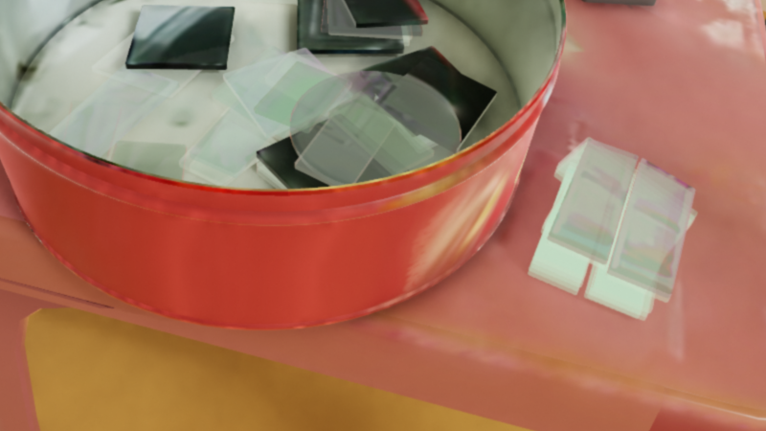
The span of the translucent grey panel seen at <638, 240> from edge to edge is 2.7 cm.
The picture puts the translucent grey panel seen at <638, 240> at a depth of 33.8 cm.
